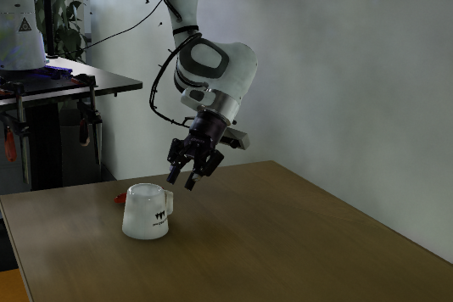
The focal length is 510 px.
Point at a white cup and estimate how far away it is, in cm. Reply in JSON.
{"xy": [149, 199], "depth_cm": 98.2}
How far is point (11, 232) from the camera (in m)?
1.013
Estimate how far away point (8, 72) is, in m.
1.463
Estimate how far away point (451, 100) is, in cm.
93.5
